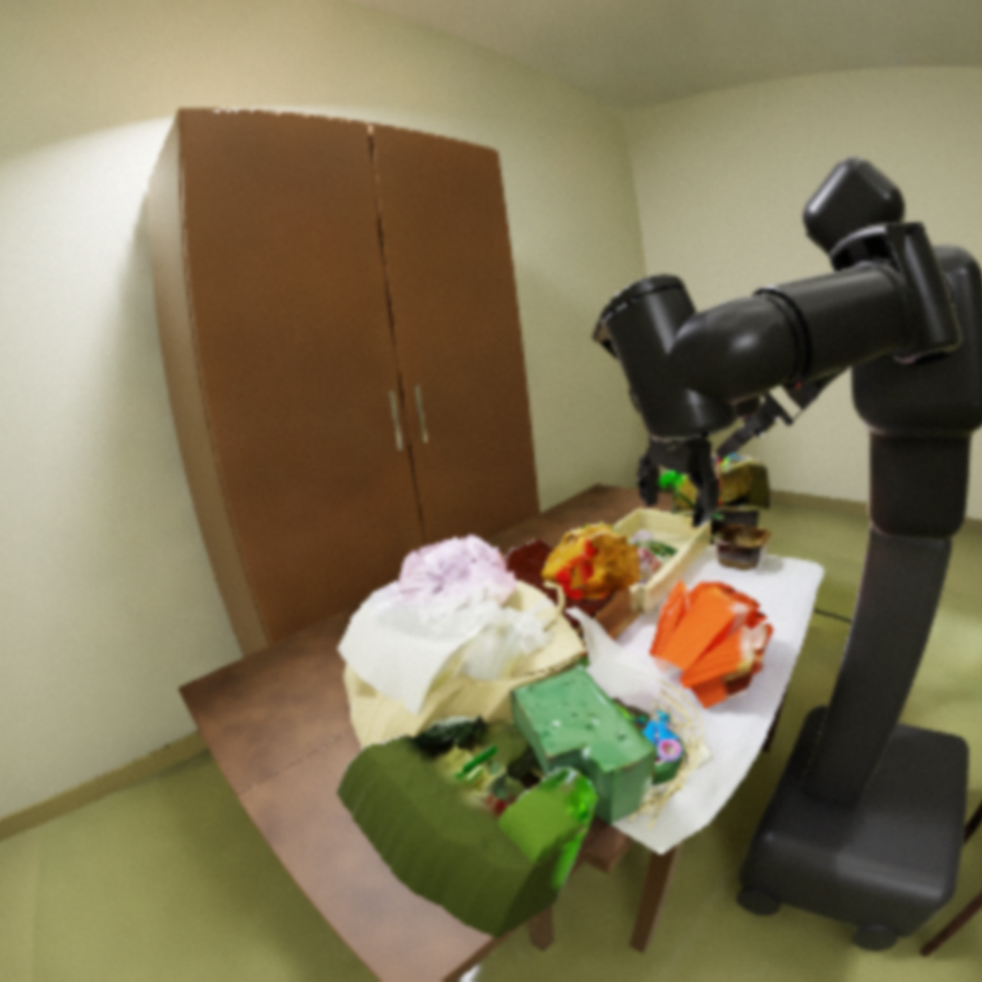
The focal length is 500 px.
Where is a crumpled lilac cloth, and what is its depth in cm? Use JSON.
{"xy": [461, 584], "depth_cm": 76.7}
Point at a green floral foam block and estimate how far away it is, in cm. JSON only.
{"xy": [612, 748], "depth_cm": 49.5}
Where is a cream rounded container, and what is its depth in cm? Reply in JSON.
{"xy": [479, 696], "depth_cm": 62.9}
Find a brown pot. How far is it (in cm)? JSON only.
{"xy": [737, 551], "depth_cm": 101.4}
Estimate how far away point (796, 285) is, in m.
0.319
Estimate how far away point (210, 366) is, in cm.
90.0
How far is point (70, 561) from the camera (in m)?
1.045
